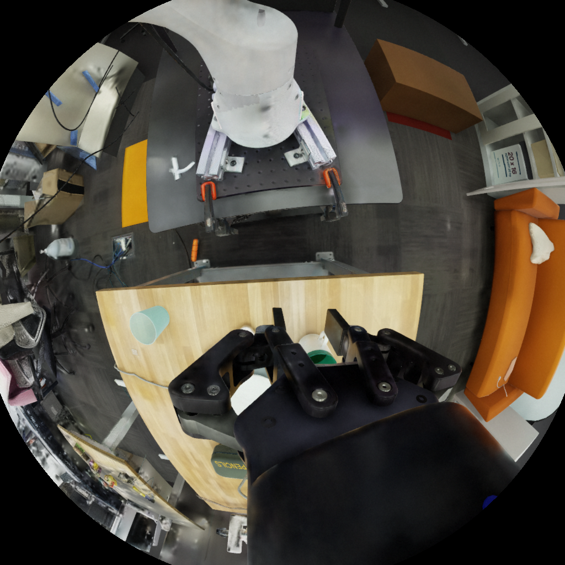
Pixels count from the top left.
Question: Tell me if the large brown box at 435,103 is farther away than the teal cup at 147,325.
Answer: Yes.

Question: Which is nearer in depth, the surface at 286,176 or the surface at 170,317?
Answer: The surface at 286,176.

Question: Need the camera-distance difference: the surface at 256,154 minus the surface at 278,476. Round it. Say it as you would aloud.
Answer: Fourteen inches.

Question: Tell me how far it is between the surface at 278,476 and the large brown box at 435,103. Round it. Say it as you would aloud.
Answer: Sixty-five inches.

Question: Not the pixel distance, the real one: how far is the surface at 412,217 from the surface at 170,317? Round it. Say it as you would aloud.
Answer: Fifty-four inches.

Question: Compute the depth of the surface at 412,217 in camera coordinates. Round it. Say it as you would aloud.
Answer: Forty-three inches.

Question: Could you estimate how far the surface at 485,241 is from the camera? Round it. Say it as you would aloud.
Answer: Forty-five inches.

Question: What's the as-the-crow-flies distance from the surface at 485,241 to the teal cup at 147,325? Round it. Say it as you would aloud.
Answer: Eighty-six inches.

